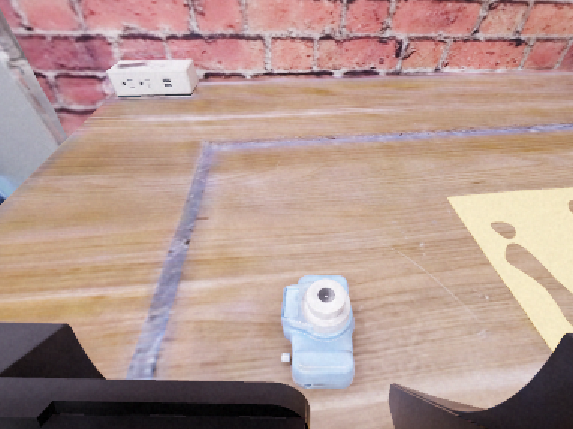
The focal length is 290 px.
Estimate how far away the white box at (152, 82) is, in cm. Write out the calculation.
True span ≈ 7.4 cm
Endpoints: (152, 59), (152, 97)
Span in pixels = 97 - 59 = 38 px
Depth = focal length · true span / span in pixels = 290 · 7.4 / 38 = 56.5 cm
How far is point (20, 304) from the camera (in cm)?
24.8
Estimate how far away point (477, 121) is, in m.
0.507
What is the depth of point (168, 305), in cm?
24.9
